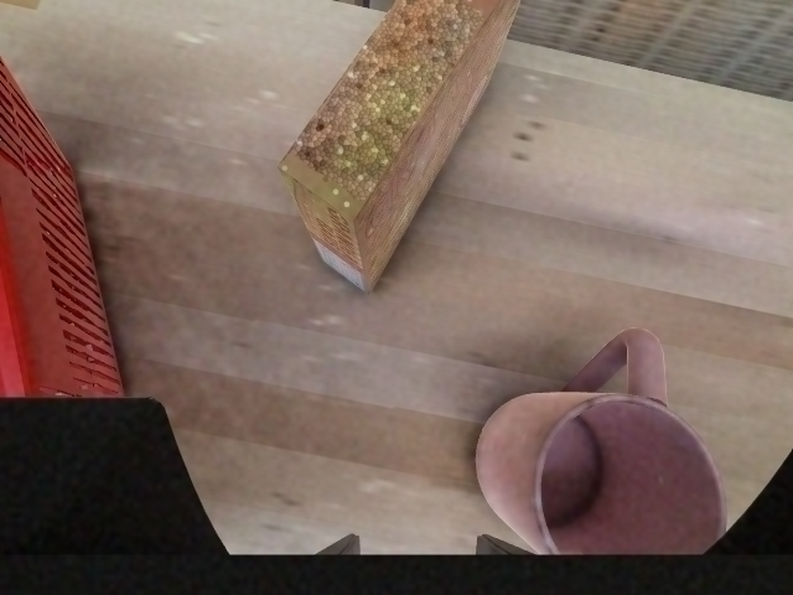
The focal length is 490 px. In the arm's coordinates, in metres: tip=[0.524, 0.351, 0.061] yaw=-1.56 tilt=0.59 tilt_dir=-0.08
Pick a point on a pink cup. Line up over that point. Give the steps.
Pink cup: at (582, 438)
Spot straight below the gripper: (388, 463)
Offset right in the image: about 0.112 m
Offset up in the image: about 0.015 m
Image right, in the arm's axes = (cos(yaw), sin(yaw)) = (cos(-1.56), sin(-1.56)) = (0.011, -1.000)
Image up, in the arm's axes = (-sin(yaw), cos(yaw)) = (1.000, 0.011)
Move = offset right * image right + offset up * image up = 0.112 * (0.011, -1.000) + 0.015 * (1.000, 0.011) = (0.016, -0.112) m
New position = tip + move = (0.524, 0.351) + (0.016, -0.112) = (0.540, 0.239) m
Distance to move = sqrt(0.016^2 + (-0.112)^2) = 0.113 m
Lined up already (within 0.02 m)? 0.113 >= 0.02, so no
